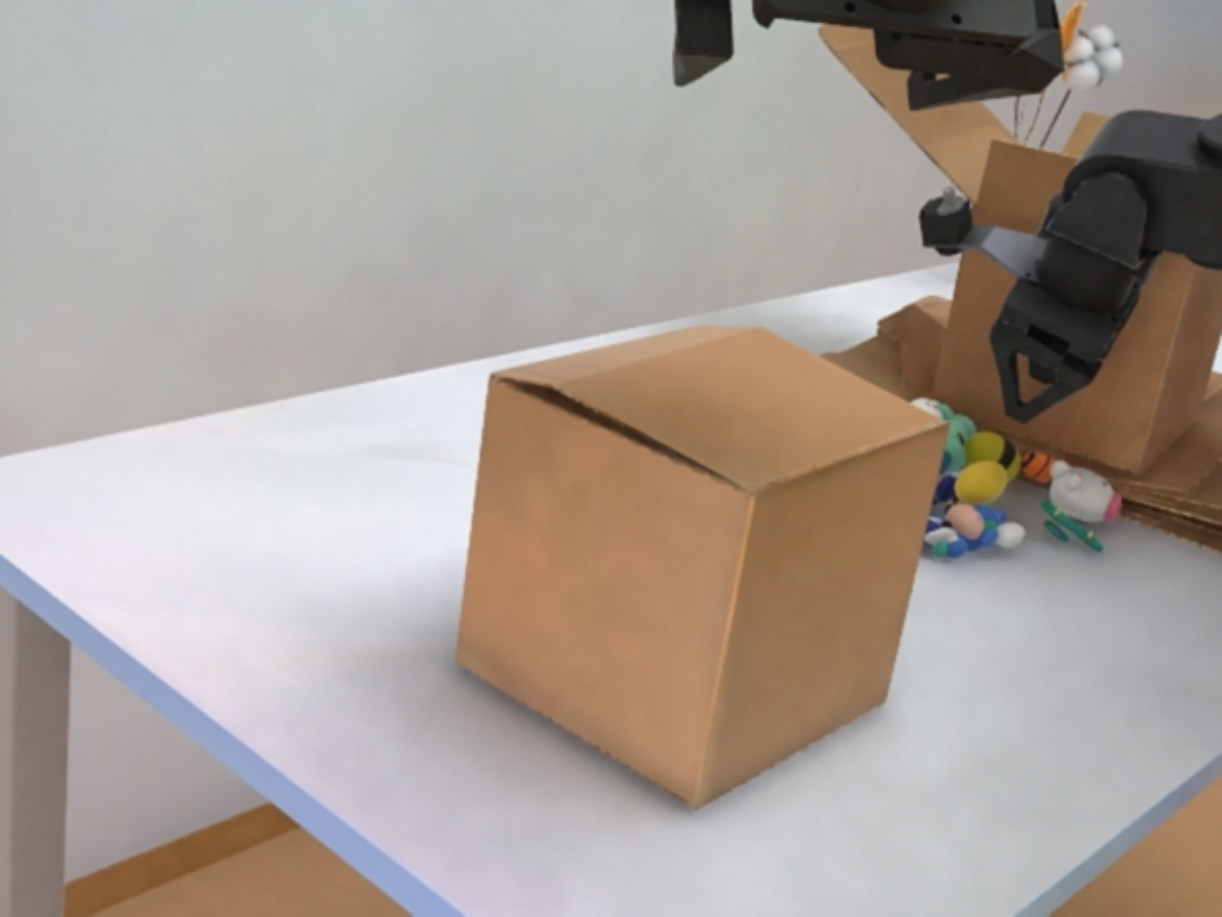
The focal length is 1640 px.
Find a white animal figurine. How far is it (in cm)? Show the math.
Position in the image: (1081, 489)
Opposite edges: (1052, 482), (1119, 508)
Size in the image = sqrt((1119 - 1052)^2 + (508 - 482)^2) = 72 px
True size ≈ 4.5 cm
Distance from the camera = focal length * true size / size in the image = 1640 * 4.5 / 72 = 102.5 cm
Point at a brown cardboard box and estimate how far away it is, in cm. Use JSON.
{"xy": [626, 552], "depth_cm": 70.9}
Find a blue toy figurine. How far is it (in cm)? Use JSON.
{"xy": [964, 528], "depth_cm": 100.4}
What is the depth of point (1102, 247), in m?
0.940
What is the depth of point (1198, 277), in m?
1.080
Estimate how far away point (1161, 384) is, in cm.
109.0
